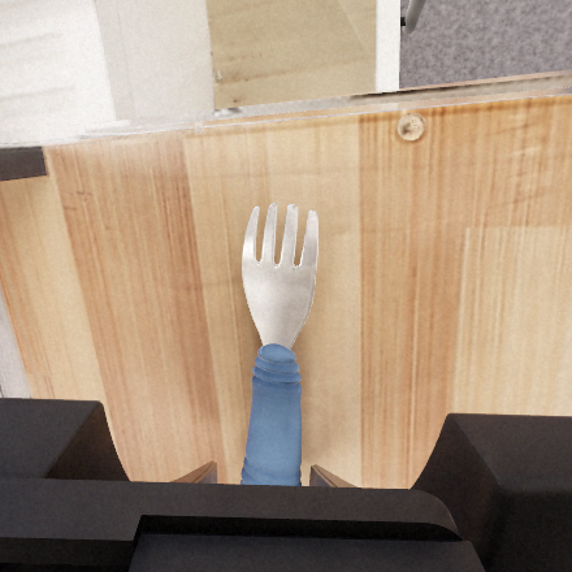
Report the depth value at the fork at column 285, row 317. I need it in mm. 125 millimeters
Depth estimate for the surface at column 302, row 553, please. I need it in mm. 34 millimeters
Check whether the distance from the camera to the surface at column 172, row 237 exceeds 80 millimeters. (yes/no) yes
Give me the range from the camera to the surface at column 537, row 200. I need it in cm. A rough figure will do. 10 centimeters
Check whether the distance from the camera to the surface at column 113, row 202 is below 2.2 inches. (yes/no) no
